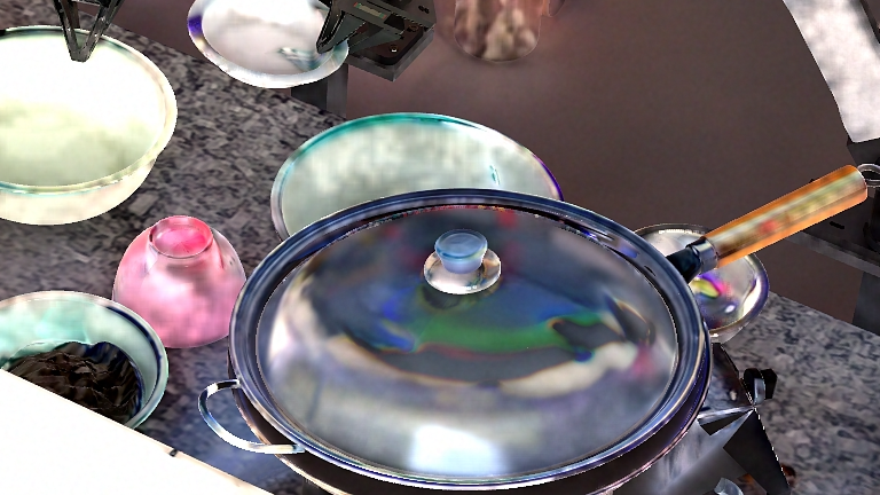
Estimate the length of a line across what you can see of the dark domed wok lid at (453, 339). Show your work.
Physical size ≈ 36.6 cm
Edge pixels: (228, 339), (704, 339)
Apparent size = 704 − 228 = 476 px
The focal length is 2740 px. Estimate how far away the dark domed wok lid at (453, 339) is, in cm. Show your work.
Depth = focal length × physical size / apparent size = 2740 × 36.6 / 476 = 210.7 cm
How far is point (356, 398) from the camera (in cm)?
201.9
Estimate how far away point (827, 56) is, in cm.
237.8
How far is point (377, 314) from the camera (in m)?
2.06
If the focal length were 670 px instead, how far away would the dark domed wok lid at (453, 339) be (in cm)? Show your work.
Depth = focal length × physical size / apparent size = 670 × 36.6 / 476 = 51.5 cm
